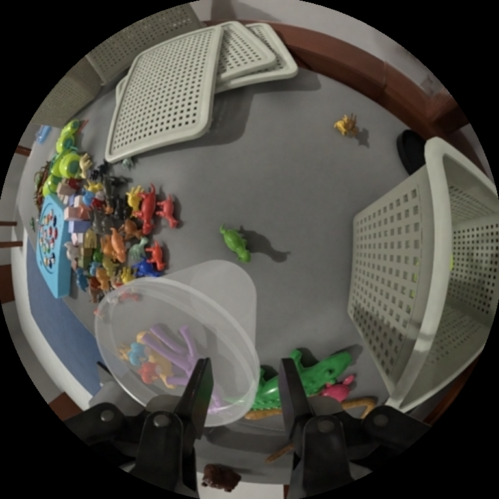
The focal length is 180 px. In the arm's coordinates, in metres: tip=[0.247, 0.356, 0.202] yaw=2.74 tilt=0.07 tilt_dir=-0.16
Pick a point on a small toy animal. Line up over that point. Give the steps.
Small toy animal: pixel (130, 225)
Going straight down, the gripper lands at: (254, 299)
Error right in the picture ≈ -0.156 m
Error up in the picture ≈ 0.087 m
Picture right, in the arm's axes = (cos(yaw), sin(yaw)) = (cos(2.74), sin(2.74)) = (-0.920, 0.391)
Picture up, in the arm's axes = (-sin(yaw), cos(yaw)) = (-0.391, -0.920)
Move = error right × picture right + error up × picture up = -0.156 × (-0.920, 0.391) + 0.087 × (-0.391, -0.920) = (0.110, -0.141) m
Target = tip + move = (0.247, 0.356) + (0.110, -0.141) = (0.357, 0.215) m
Length of the move = √(0.110² + (-0.141)²) = 0.179 m
Already lined up (within 0.02 m)? 0.179 ≥ 0.02, so no
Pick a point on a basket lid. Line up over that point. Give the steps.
Basket lid: pixel (210, 60)
Going straight down, the gripper lands at: (254, 299)
Error right in the picture ≈ -0.057 m
Error up in the picture ≈ 0.314 m
Picture right, in the arm's axes = (cos(yaw), sin(yaw)) = (cos(2.74), sin(2.74)) = (-0.920, 0.391)
Picture up, in the arm's axes = (-sin(yaw), cos(yaw)) = (-0.391, -0.920)
Move = error right × picture right + error up × picture up = -0.057 × (-0.920, 0.391) + 0.314 × (-0.391, -0.920) = (-0.070, -0.311) m
Target = tip + move = (0.247, 0.356) + (-0.070, -0.311) = (0.177, 0.045) m
Length of the move = √((-0.070)² + (-0.311)²) = 0.319 m
Already lined up (within 0.02 m)? 0.319 ≥ 0.02, so no
